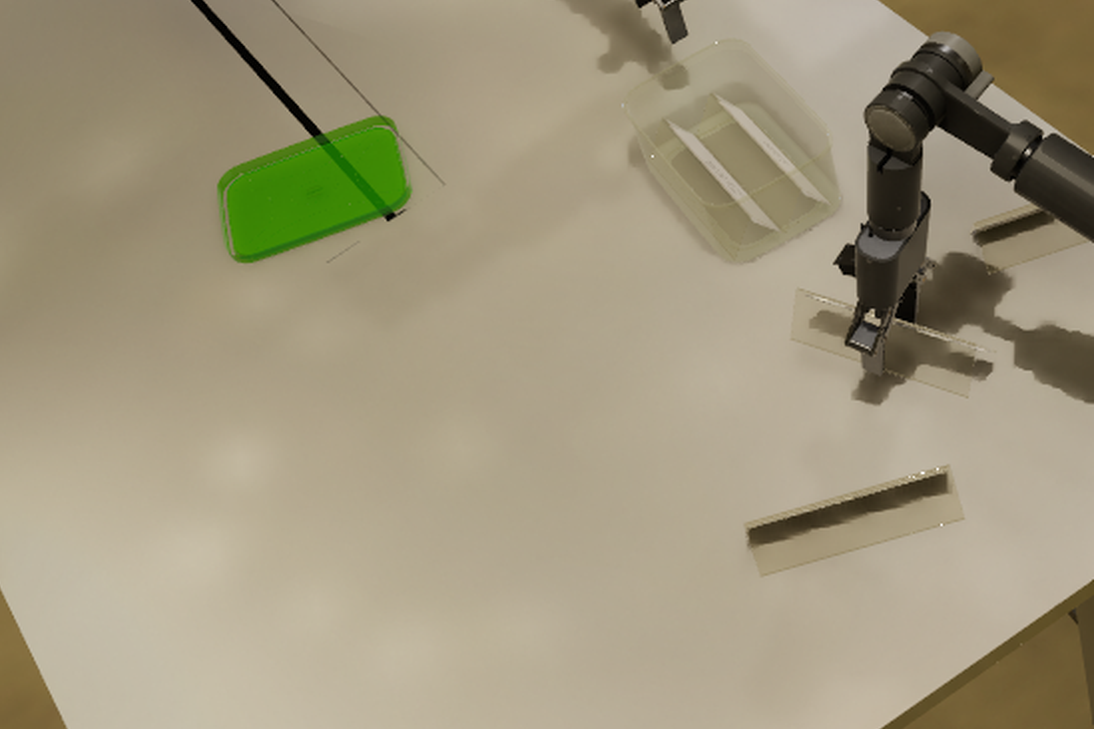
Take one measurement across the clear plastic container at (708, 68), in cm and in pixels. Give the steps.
Physical size ~ 18.0 cm
Opposite edges: (665, 189), (808, 107)
Size in pixels = sqrt((808 - 665)**2 + (189 - 107)**2) = 165 px
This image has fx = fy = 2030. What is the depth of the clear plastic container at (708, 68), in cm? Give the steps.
Distance from the camera = focal length * physical size / size in pixels = 2030 * 18.0 / 165 = 221.5 cm
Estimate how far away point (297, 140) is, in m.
2.542
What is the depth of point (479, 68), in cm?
252.3
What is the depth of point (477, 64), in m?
2.529
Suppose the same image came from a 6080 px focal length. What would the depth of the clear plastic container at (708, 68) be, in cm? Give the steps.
Distance from the camera = focal length * physical size / size in pixels = 6080 * 18.0 / 165 = 663.3 cm
